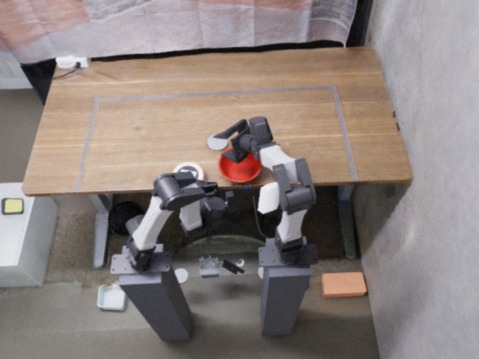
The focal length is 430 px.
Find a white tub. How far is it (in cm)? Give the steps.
Location: (114, 294)
Opposite edges: (98, 295), (126, 297)
Size in pixels = sqrt((126 - 98)^2 + (297 - 295)^2) = 28 px
True size: about 14.4 cm
Distance = focal length * true size / size in pixels = 430 * 14.4 / 28 = 221.1 cm
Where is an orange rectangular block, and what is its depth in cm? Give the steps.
Location: (337, 287)
Opposite edges: (321, 285), (365, 283)
Size in pixels = sqrt((365 - 321)^2 + (285 - 283)^2) = 44 px
True size: about 22.3 cm
Distance = focal length * true size / size in pixels = 430 * 22.3 / 44 = 217.9 cm
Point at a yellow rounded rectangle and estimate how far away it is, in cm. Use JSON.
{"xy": [13, 206], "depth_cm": 222.5}
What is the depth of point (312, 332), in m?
2.178
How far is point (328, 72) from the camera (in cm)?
193.6
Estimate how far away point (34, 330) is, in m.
2.208
